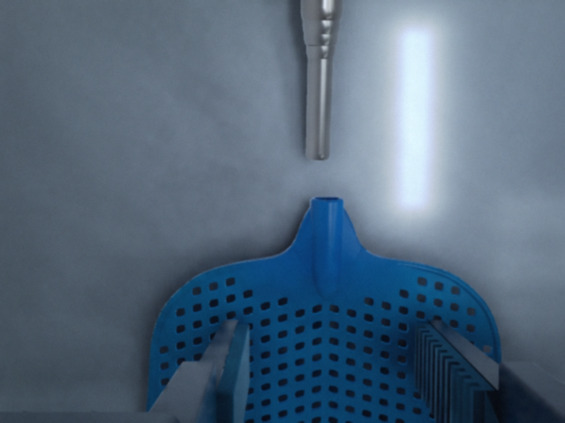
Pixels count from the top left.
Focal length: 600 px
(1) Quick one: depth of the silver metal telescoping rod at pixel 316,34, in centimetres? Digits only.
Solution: 13.5
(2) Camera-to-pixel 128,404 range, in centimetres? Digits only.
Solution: 16.1
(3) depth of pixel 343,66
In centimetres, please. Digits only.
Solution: 14.9
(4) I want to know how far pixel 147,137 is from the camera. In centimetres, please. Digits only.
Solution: 15.1
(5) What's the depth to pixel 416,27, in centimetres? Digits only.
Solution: 14.8
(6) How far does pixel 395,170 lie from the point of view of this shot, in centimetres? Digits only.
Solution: 15.2
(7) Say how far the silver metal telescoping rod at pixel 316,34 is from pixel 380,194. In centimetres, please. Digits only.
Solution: 4.4
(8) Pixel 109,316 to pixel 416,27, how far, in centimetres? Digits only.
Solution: 10.8
